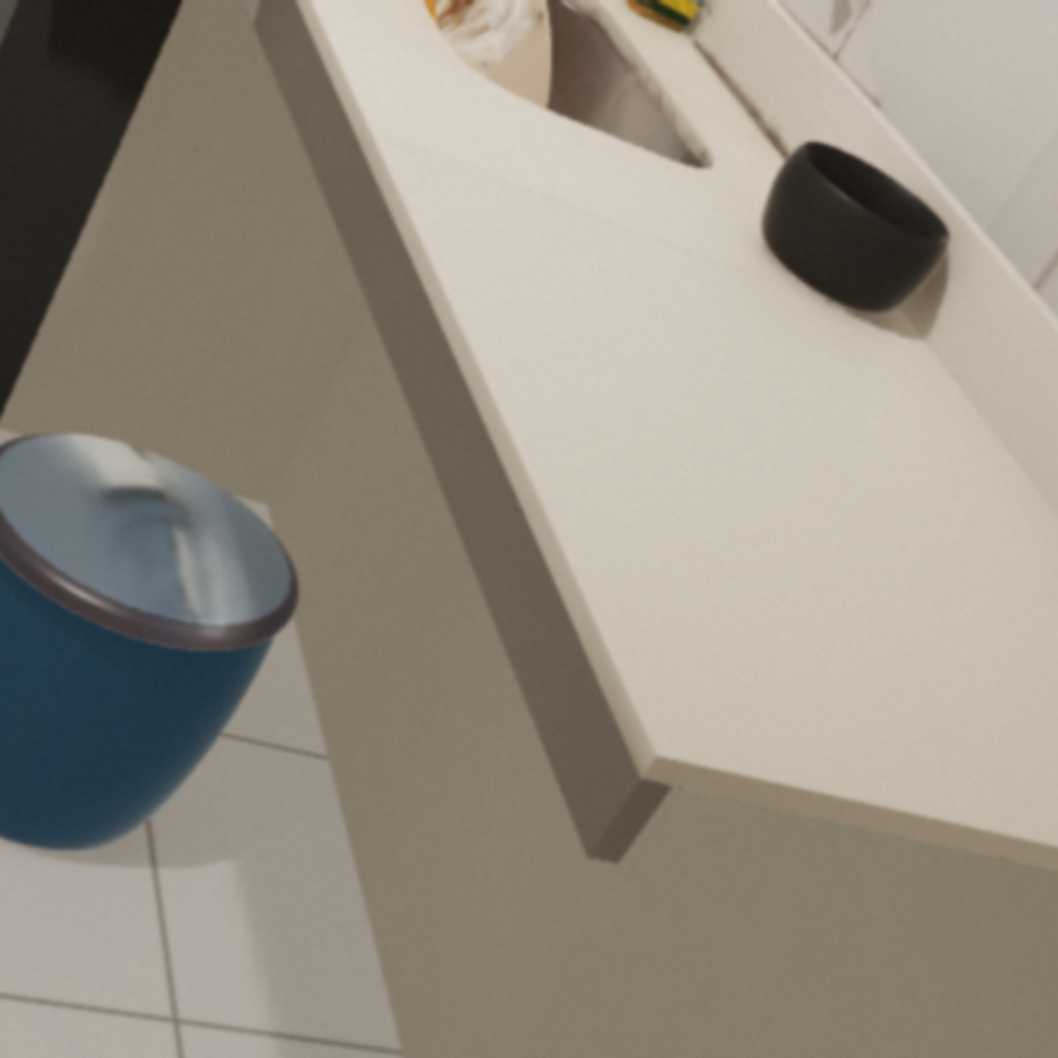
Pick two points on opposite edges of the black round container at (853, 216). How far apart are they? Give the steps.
Actual span ≈ 16.3 cm
Opposite edges: (774, 181), (925, 281)
Span in the image = sqrt((925 - 774)^2 + (281 - 181)^2) = 181 px
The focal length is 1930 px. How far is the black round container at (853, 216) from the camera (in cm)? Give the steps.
Depth = focal length * actual span / span in the image = 1930 * 16.3 / 181 = 173.8 cm
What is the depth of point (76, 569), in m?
1.867
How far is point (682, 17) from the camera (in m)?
2.242
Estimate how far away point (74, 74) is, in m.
1.893
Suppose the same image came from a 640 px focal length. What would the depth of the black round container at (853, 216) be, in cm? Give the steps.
Depth = focal length * actual span / span in the image = 640 * 16.3 / 181 = 57.6 cm
